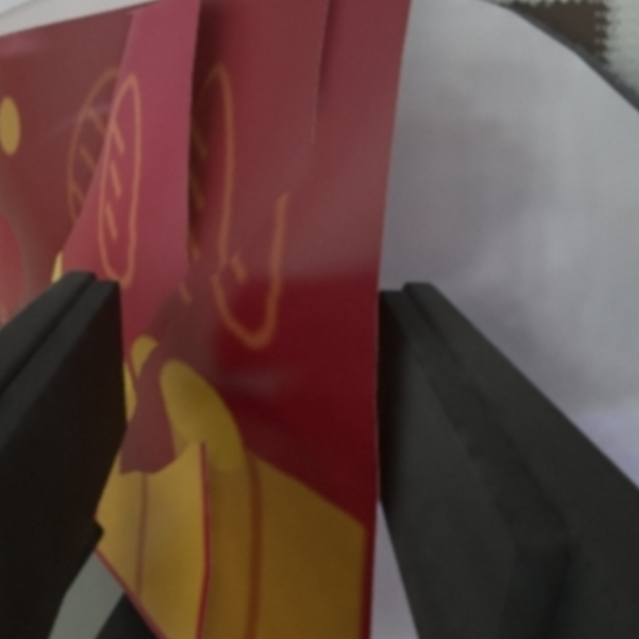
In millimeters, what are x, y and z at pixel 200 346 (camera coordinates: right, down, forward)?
(-16, 3, 73)

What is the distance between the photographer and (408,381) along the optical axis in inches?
2.27

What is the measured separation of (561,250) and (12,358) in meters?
0.062

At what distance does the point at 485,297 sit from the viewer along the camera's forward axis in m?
0.080

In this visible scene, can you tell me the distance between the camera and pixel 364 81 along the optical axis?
0.051 m

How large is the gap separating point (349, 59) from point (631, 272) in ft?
0.130

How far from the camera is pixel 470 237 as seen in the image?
7.9 cm

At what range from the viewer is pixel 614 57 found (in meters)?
0.066

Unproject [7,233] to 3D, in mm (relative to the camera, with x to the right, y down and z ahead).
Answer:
(-75, -21, 125)

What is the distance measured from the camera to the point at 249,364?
0.220ft

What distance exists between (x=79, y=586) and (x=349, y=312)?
219mm

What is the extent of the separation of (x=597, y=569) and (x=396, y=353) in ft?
0.102

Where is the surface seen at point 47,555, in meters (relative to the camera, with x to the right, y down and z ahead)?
(-0.023, 0.020, 0.047)

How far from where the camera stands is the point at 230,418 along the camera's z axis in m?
0.076

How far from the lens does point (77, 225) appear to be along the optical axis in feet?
0.321

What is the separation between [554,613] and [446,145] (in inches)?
2.25

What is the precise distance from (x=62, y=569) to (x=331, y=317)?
35mm

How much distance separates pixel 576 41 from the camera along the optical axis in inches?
2.66
